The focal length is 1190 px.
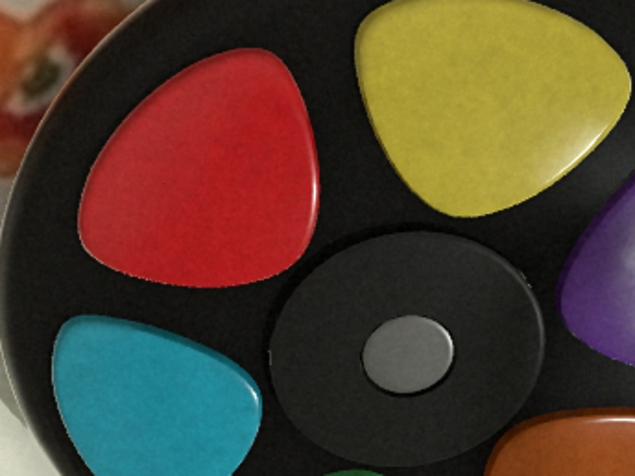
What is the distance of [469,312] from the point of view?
0.747 feet

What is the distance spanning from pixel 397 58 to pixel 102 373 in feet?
0.273

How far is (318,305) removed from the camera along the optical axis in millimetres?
224

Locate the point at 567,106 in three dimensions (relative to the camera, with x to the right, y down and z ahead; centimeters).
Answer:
(4.4, -2.3, 21.2)

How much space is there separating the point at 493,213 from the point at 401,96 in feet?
0.099

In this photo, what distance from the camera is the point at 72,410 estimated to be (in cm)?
23.5

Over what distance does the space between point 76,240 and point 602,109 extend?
0.325 ft

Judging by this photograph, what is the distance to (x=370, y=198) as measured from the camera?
218 millimetres

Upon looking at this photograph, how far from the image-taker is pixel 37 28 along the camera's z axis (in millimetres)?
231

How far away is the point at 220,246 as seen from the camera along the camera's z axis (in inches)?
8.55

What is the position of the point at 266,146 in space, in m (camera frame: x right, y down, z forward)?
(-0.009, -0.016, 0.210)

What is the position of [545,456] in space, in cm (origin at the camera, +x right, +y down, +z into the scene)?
(4.7, 4.5, 24.5)

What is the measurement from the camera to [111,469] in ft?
0.794

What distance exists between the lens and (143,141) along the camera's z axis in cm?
21.0

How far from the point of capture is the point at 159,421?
0.235 meters
